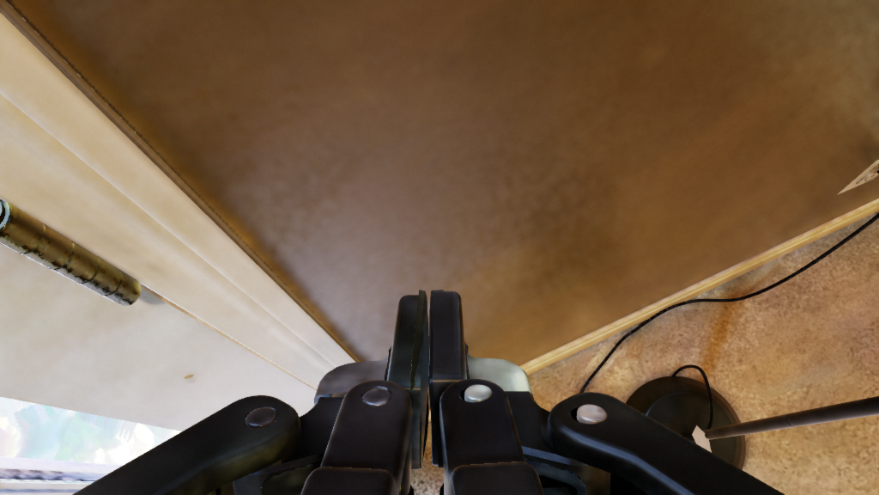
| point (287, 97) offset from fingertips | 63 millimeters left, 31 millimeters up, 146 millimeters forward |
| point (87, 369) offset from fingertips | 236 millimeters left, 167 millimeters down, 234 millimeters forward |
| point (119, 171) offset from fingertips | 121 millimeters left, 10 millimeters up, 104 millimeters forward |
